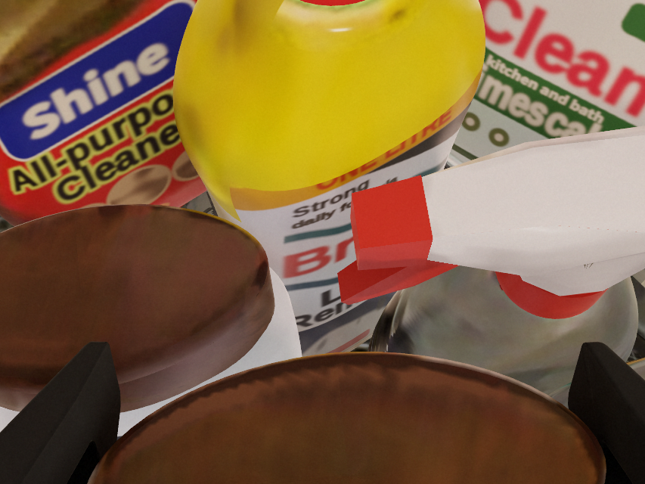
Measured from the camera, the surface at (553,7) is 23 cm away.
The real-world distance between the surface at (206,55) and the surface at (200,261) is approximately 5 cm.
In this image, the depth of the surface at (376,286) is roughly 21 cm.
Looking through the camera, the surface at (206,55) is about 20 cm away.
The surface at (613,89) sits 25 cm from the camera.
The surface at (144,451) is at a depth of 12 cm.
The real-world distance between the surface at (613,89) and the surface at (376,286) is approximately 10 cm.
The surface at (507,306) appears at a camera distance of 23 cm.
